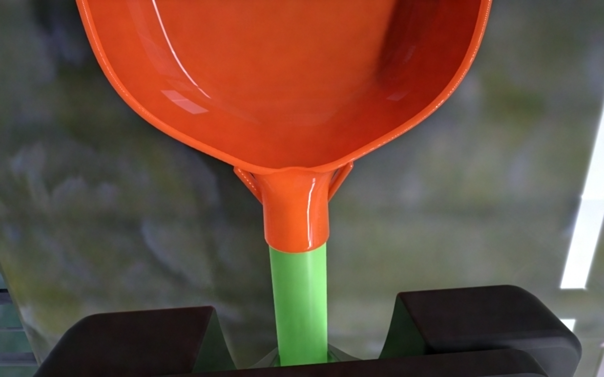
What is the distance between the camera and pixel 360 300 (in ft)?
0.497

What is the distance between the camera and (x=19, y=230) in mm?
148

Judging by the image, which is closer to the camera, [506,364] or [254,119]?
[506,364]

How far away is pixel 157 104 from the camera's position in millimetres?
97

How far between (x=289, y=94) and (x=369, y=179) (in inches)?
1.85

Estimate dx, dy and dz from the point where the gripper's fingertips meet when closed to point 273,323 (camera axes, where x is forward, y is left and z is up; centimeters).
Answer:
(1.1, 1.3, 0.9)

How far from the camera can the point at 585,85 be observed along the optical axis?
4.58 inches

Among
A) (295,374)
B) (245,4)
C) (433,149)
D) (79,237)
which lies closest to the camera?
(295,374)

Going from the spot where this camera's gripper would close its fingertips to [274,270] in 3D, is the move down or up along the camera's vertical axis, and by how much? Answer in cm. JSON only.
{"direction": "up", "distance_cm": 4.7}

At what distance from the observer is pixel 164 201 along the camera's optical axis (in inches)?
5.49

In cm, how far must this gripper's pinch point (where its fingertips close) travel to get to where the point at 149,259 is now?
8.0

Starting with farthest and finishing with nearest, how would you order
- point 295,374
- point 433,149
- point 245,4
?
point 433,149, point 245,4, point 295,374

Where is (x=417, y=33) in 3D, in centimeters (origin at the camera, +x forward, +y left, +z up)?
(9.9, -3.5, 4.7)

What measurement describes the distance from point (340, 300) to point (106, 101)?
0.128 meters

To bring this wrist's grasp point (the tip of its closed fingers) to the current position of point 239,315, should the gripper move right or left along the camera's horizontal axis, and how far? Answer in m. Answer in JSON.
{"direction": "left", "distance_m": 0.029}

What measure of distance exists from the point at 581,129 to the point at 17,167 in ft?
0.728

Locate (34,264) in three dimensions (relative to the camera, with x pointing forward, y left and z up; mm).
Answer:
(154, 125, -35)

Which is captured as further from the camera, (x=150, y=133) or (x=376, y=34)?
(x=150, y=133)

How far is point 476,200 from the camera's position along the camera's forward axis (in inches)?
5.22

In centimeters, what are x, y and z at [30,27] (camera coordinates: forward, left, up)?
(11.9, 9.8, 5.8)

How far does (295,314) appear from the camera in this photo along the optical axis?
110mm

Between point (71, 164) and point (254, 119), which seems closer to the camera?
point (254, 119)

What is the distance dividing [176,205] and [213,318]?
4.05 inches

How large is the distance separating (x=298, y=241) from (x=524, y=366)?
67mm

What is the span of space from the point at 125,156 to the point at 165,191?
21 millimetres

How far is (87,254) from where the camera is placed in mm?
150

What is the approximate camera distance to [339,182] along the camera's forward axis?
99mm
